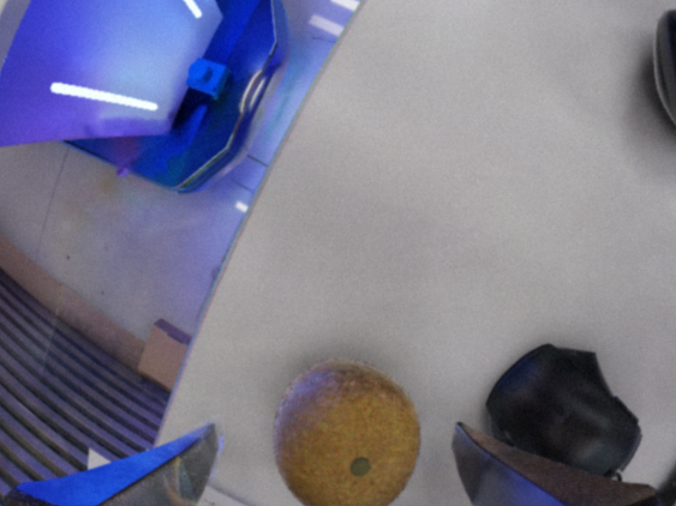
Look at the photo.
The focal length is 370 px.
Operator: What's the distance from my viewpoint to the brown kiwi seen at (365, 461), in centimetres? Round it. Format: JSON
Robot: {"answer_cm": 10}
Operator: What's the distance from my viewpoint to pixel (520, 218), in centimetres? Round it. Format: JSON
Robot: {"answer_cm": 15}
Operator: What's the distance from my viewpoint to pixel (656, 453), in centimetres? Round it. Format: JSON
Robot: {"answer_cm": 17}
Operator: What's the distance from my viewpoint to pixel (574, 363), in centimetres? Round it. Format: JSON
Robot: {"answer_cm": 14}
